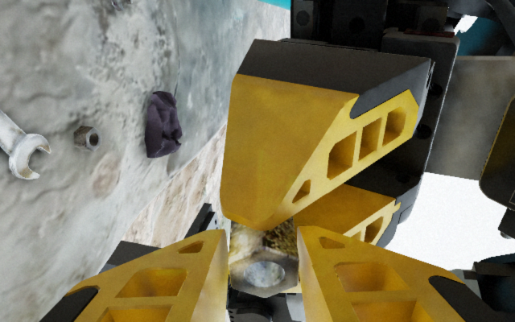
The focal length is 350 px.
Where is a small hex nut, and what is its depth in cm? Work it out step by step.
Location: (92, 135)
Endpoints: (86, 150), (88, 126)
Apparent size = √((88 - 86)² + (150 - 126)²) = 24 px
True size ≈ 1.9 cm
Distance = focal length · true size / apparent size = 350 · 1.9 / 24 = 27.7 cm
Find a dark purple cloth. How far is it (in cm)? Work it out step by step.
Location: (165, 134)
Endpoints: (156, 91), (166, 155)
Apparent size = √((166 - 156)² + (155 - 91)²) = 65 px
True size ≈ 7.0 cm
Distance = focal length · true size / apparent size = 350 · 7.0 / 65 = 37.7 cm
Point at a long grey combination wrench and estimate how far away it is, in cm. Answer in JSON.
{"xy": [18, 139], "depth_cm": 21.5}
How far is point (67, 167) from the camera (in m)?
0.261
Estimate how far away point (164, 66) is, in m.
0.393
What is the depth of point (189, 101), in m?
0.462
